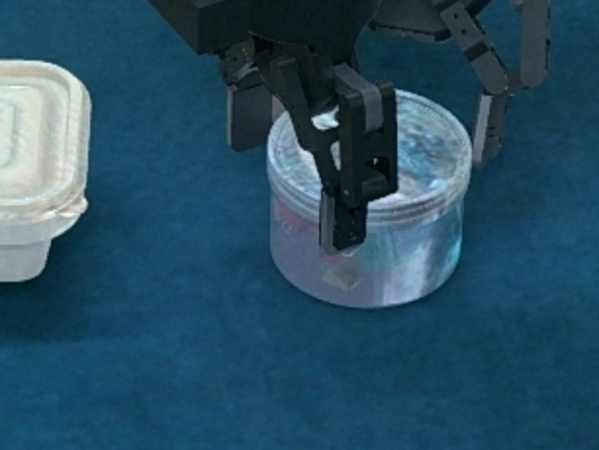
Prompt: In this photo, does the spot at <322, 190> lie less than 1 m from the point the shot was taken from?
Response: Nope.

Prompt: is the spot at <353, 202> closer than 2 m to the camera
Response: Yep.

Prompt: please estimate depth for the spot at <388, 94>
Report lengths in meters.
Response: Around 1.29 m.

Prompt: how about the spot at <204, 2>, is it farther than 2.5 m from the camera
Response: Nope.

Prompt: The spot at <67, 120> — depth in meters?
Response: Around 1.42 m.

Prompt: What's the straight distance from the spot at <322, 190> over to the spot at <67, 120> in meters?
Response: Around 0.16 m.

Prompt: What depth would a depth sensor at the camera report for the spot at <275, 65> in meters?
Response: Around 1.32 m.

